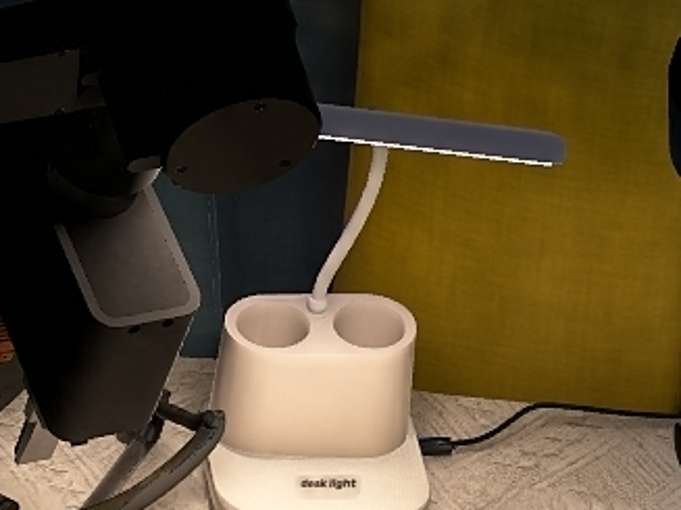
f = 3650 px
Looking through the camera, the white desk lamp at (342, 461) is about 5.6 ft away.
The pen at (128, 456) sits 5.5 ft from the camera.
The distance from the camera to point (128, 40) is 4.2 ft.
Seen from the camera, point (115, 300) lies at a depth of 4.6 ft.
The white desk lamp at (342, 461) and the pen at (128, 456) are 0.3 ft apart.
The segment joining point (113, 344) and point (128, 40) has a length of 0.5 ft.
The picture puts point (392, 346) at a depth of 5.5 ft.
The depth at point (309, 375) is 5.5 ft.
